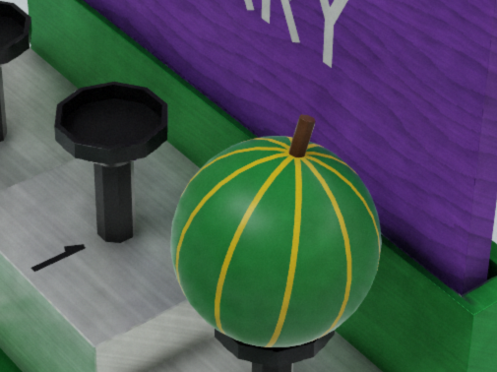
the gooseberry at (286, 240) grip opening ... 4 cm
